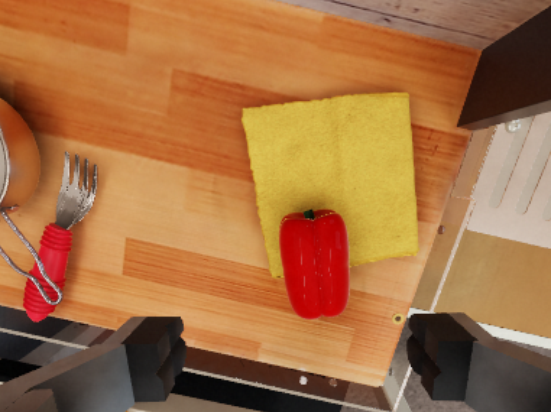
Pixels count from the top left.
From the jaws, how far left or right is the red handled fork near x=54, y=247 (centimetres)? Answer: 17 cm left.
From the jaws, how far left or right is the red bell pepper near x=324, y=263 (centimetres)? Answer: 2 cm right.
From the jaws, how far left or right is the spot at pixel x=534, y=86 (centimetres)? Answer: 11 cm right.
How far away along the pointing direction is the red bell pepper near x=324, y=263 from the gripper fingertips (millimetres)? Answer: 79 mm.
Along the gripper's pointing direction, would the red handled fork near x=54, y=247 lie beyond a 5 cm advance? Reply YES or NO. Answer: YES.
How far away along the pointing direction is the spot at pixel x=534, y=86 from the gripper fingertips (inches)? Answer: 3 in.
